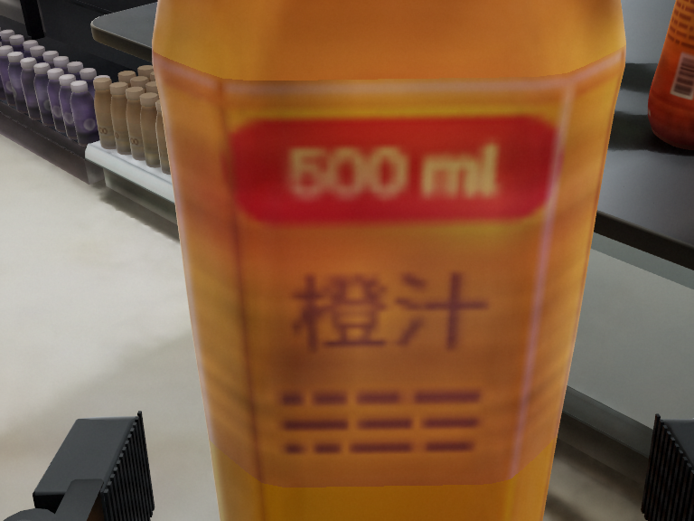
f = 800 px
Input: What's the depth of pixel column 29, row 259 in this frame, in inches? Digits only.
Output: 70.2
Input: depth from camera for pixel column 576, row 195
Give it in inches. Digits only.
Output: 4.2
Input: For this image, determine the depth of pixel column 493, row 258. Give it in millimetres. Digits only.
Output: 106
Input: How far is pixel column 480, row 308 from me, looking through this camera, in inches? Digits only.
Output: 4.3
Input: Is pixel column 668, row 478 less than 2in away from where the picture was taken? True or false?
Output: false
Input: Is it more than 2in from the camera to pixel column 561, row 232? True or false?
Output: true
